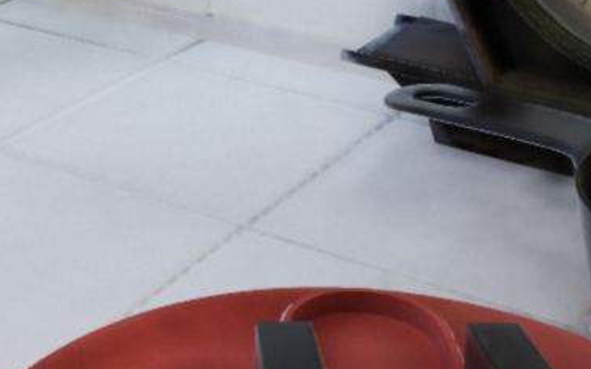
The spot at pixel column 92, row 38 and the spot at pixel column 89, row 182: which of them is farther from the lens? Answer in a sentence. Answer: Depth comparison of the spot at pixel column 92, row 38 and the spot at pixel column 89, row 182: the farther is the spot at pixel column 92, row 38.
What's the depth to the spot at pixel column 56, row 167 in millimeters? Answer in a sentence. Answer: In this image, the depth of the spot at pixel column 56, row 167 is roughly 458 millimeters.
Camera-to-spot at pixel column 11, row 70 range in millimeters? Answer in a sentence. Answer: The scene depth at the spot at pixel column 11, row 70 is 540 millimeters.
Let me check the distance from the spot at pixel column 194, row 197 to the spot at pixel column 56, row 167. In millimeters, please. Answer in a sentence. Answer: Taking depth into account, the spot at pixel column 194, row 197 and the spot at pixel column 56, row 167 are 55 millimeters apart.
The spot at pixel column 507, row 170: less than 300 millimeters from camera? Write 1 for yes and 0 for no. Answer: 0
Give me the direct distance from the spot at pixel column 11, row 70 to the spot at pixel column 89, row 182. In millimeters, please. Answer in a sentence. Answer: As the crow flies, the spot at pixel column 11, row 70 to the spot at pixel column 89, row 182 is 115 millimeters.
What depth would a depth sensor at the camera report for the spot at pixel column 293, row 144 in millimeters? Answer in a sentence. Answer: In camera coordinates, the spot at pixel column 293, row 144 has a depth of 481 millimeters.
